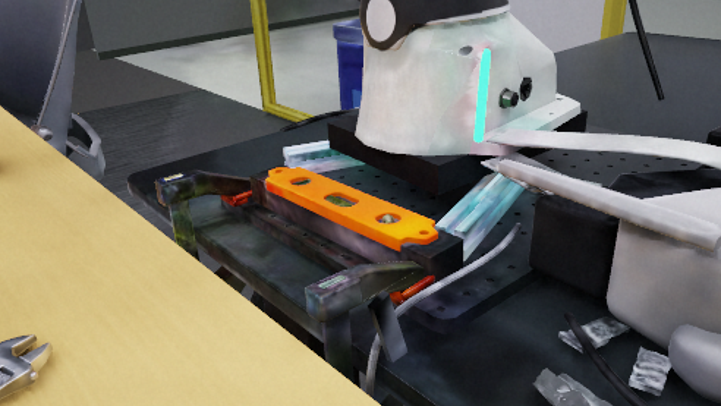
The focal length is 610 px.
Give the depth of the spot at pixel (44, 52) relative to the camera. No need to be exact. about 112cm
what is distance between the spot at pixel (702, 271) and the orange spirit level at (312, 204)
No need to be exact. about 28cm
What is the distance between the camera and the orange spirit level at (312, 204)? No need to be exact. about 50cm
Estimate depth: the spot at pixel (261, 339). No need to be exact. about 38cm
Which lies at the greater depth: the spot at pixel (113, 315) or the spot at pixel (172, 249)? the spot at pixel (172, 249)
Is it the spot at pixel (427, 24) or the white equipment at (636, 255) that's farther from the camera? the spot at pixel (427, 24)
